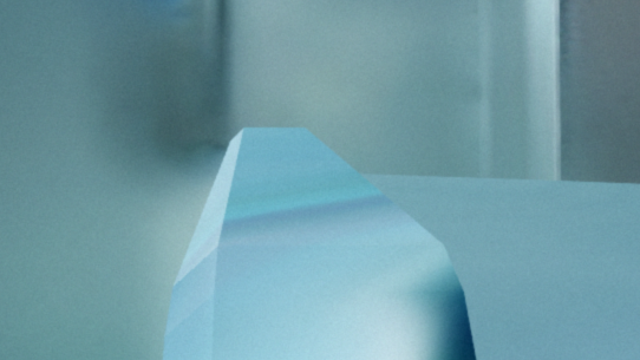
The distance between the camera and pixel column 400, row 280 comes out to one hundred ten millimetres.
The depth of pixel column 206, row 320 is one hundred five millimetres.
The distance from the camera to pixel column 448, row 331 is one hundred four millimetres.
Pixel column 517, row 316 is at a depth of one hundred sixty-six millimetres.
